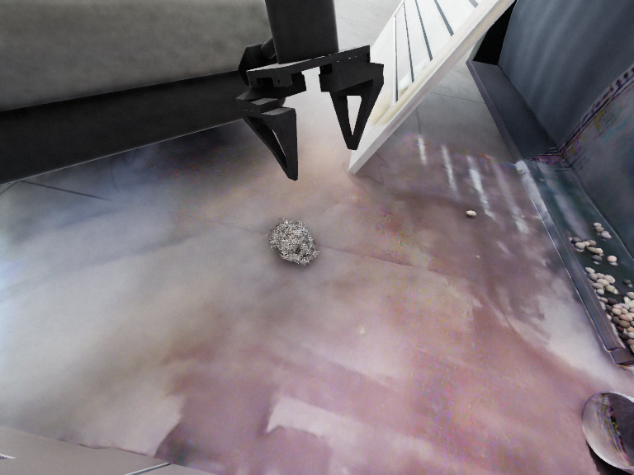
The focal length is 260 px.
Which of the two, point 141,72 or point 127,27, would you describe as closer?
point 127,27

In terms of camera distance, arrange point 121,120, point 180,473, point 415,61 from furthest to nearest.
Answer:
1. point 415,61
2. point 121,120
3. point 180,473

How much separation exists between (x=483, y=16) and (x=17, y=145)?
1.665 ft

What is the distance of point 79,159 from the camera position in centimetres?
31.1

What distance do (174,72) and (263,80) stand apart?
0.525 ft

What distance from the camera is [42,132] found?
27.4cm

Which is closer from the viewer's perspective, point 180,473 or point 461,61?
point 180,473

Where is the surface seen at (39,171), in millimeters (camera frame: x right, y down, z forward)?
(-320, -76, 295)

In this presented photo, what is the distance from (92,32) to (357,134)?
28.8 centimetres

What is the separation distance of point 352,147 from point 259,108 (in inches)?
5.30

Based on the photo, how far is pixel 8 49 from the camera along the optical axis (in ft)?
0.752

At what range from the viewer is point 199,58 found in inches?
12.86

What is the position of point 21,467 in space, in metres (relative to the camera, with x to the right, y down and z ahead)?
(-0.134, 0.105, 0.116)

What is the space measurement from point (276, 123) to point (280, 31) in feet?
0.243

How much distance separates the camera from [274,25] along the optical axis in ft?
0.681

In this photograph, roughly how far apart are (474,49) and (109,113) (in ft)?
3.567

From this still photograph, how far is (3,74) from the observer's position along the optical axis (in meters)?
0.236

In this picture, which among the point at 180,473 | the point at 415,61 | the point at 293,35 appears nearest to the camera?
the point at 180,473

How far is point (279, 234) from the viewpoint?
0.333 metres

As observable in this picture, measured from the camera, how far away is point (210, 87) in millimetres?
358

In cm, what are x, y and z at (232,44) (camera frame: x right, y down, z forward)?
(-11.2, -25.6, 33.9)

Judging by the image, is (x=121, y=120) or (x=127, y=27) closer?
(x=127, y=27)

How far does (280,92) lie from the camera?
0.804 ft
